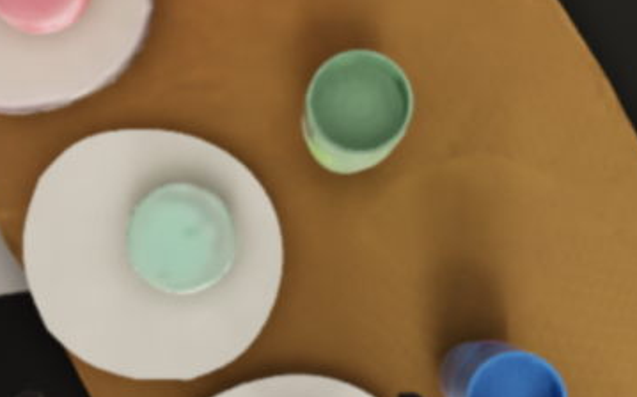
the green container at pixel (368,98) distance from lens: 223mm
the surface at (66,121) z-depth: 257mm
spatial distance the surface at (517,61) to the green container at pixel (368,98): 63mm
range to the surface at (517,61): 265mm
